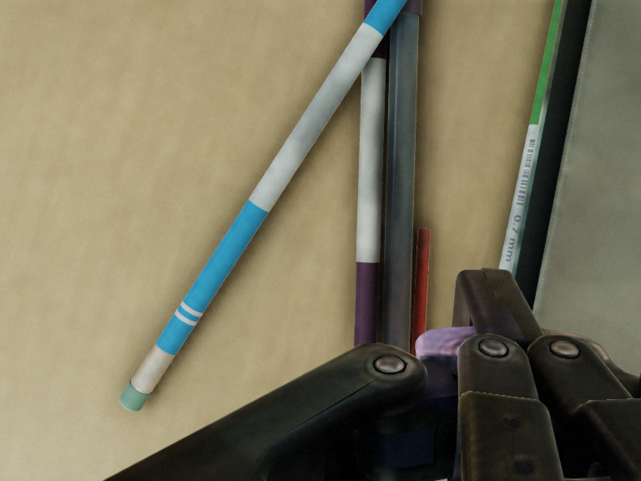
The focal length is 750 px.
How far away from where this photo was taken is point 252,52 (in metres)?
0.220

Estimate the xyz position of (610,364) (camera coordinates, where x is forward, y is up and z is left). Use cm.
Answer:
(13.2, -2.2, -5.2)

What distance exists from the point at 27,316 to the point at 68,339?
0.014 metres

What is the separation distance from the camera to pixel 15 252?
224 millimetres

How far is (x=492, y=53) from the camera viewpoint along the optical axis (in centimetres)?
21.8

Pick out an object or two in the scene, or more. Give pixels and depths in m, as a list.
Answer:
- purple white pencil [370,276]: 0.215 m
- dark pen [402,179]: 0.211 m
- small red rod [421,301]: 0.217 m

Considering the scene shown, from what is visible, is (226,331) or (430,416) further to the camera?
(226,331)

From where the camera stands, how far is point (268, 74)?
220mm

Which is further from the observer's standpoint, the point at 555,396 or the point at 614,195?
the point at 614,195

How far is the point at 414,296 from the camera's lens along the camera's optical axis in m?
0.219

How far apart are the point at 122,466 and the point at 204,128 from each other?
103mm

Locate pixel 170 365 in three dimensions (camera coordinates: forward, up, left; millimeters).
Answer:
(224, -37, 44)

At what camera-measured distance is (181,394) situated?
0.224 metres

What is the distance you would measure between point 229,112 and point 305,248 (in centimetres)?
4.5

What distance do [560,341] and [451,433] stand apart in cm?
2.5

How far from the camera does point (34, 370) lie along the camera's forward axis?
225mm

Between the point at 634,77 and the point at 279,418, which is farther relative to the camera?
the point at 634,77

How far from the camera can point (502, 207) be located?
8.66 inches
